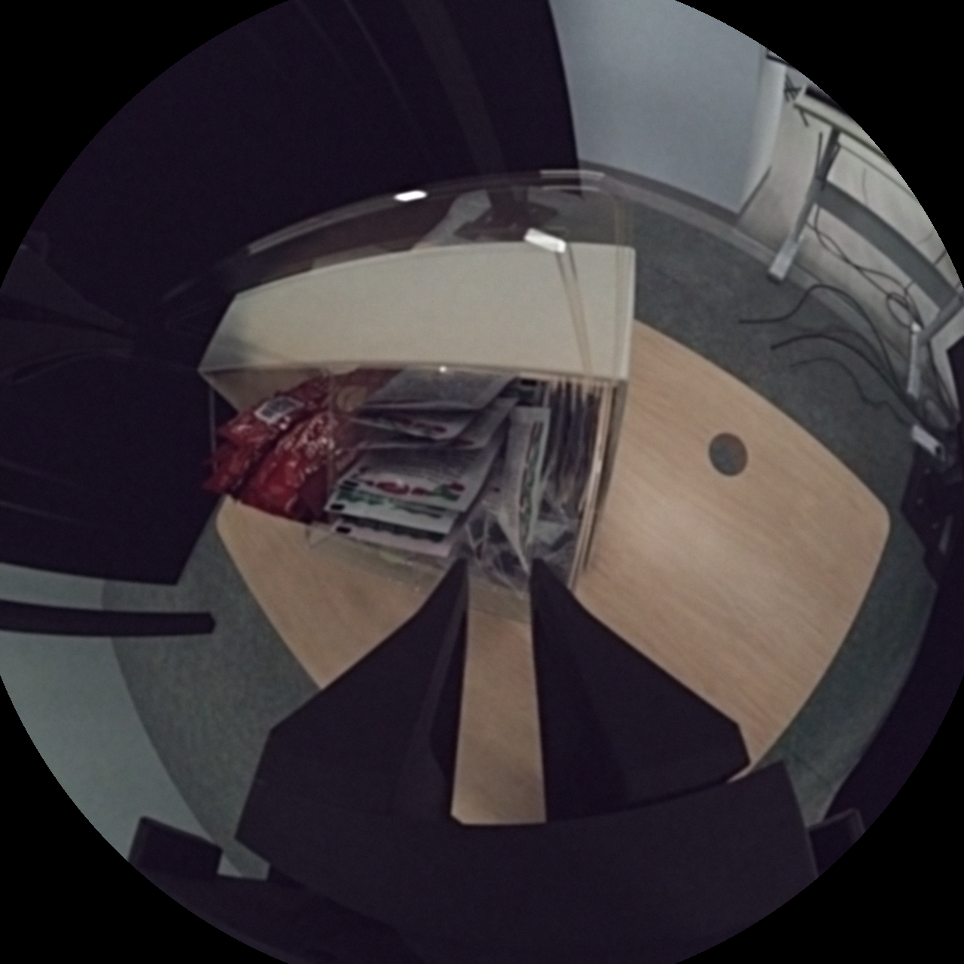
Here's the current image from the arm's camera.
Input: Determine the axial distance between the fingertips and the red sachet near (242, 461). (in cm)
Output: 9.5
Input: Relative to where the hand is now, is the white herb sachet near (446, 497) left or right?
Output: left
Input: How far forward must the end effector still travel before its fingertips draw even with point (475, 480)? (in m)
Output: 0.070
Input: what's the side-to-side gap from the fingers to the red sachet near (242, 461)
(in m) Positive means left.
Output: 0.163
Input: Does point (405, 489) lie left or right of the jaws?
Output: left
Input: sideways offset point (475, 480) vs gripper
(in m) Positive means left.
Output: 0.010
